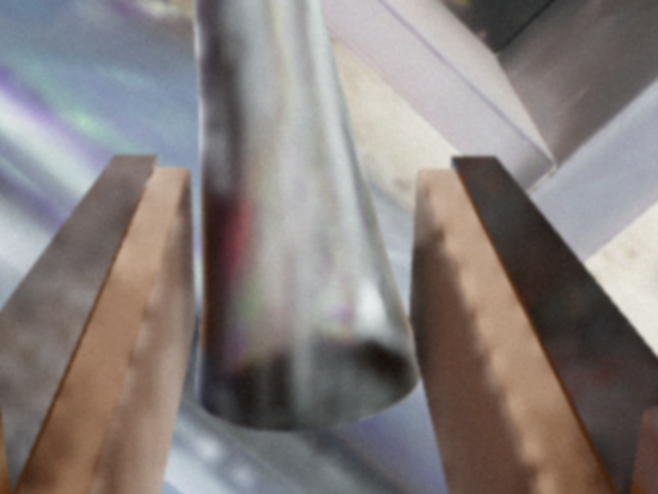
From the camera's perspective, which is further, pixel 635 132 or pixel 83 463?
pixel 635 132

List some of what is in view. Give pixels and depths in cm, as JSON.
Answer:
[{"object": "long silver metal bar", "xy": [296, 339], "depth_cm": 7.7}]

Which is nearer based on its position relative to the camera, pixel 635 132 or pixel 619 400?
pixel 619 400

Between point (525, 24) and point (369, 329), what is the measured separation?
0.763 feet

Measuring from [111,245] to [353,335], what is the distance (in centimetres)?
2.2

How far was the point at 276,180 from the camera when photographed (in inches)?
2.96

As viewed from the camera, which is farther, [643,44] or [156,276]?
[643,44]

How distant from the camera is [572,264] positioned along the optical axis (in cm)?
6.4

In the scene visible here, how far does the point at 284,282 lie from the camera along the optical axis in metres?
0.08

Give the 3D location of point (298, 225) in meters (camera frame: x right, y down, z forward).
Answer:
(-0.002, -0.002, 0.076)

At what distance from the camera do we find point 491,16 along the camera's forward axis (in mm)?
292

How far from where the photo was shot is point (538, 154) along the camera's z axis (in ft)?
0.69

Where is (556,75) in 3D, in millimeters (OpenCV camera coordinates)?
(56, -43, 249)

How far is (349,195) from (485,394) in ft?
0.09

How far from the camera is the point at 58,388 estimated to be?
0.05 meters

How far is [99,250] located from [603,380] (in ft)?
0.11

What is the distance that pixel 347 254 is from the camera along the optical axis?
7.7 centimetres

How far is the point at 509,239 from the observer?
67 mm
